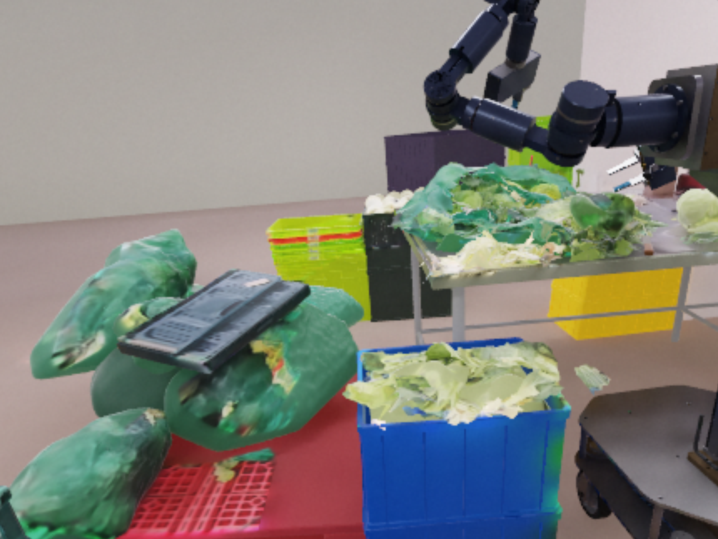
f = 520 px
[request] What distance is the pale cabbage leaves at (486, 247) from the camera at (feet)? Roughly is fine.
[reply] Around 5 feet.
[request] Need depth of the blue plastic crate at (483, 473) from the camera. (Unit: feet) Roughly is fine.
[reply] Somewhere near 4 feet.
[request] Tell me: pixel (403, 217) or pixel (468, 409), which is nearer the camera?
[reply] I'd say pixel (468, 409).
